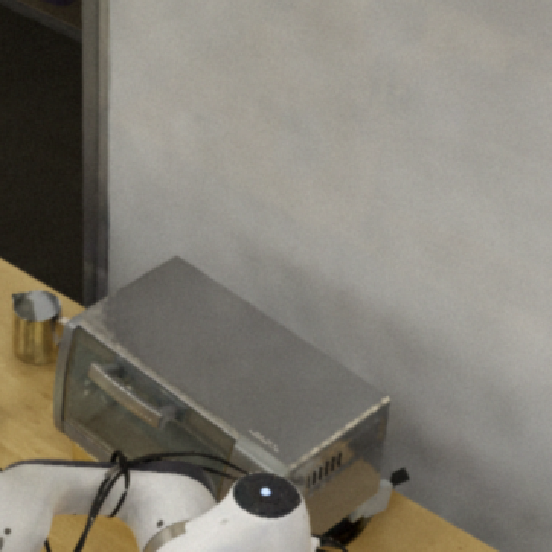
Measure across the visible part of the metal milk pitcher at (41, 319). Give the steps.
Real span ≈ 11.1 cm
Edge pixels: (41, 289), (41, 365)
Span in pixels = 365 − 289 = 76 px
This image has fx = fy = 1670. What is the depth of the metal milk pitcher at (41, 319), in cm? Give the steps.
Depth = focal length × real span ÷ span in pixels = 1670 × 11.1 ÷ 76 = 243.9 cm
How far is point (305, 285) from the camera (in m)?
2.48
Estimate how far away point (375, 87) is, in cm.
219.1
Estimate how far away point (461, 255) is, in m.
2.24
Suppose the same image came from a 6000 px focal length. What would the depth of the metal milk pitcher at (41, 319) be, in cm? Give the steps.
Depth = focal length × real span ÷ span in pixels = 6000 × 11.1 ÷ 76 = 876.3 cm
